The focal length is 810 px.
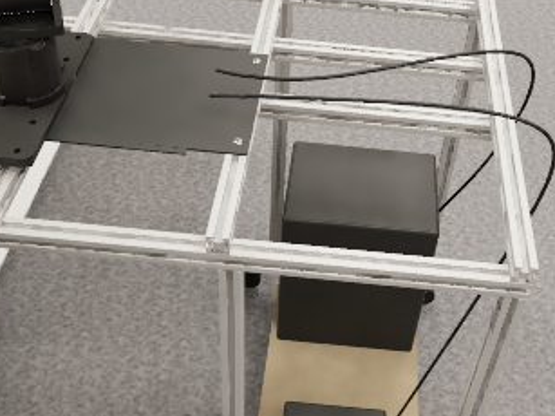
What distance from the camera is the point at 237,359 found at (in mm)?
787

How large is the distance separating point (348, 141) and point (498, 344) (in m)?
0.993

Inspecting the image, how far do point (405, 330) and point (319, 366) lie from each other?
138 millimetres

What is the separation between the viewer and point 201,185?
1.588 meters

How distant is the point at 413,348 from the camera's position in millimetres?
1219

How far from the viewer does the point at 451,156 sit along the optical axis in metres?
1.154

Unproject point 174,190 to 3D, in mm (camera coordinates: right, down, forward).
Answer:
(-196, -34, 1575)

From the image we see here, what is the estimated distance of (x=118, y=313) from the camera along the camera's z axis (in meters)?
1.364

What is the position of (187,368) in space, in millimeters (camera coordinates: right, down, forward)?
(-139, 250, 1292)

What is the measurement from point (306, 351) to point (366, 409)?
0.146 m

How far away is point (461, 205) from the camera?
156.8 cm

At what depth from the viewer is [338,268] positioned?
0.679 metres

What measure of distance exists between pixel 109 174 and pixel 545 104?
979mm

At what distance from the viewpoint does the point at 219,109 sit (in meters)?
0.784

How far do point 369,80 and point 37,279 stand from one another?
0.867m

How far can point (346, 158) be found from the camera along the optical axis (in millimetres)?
1126

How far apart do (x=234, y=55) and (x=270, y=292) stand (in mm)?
633

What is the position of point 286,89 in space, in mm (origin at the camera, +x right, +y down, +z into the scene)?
(14, -162, 1099)
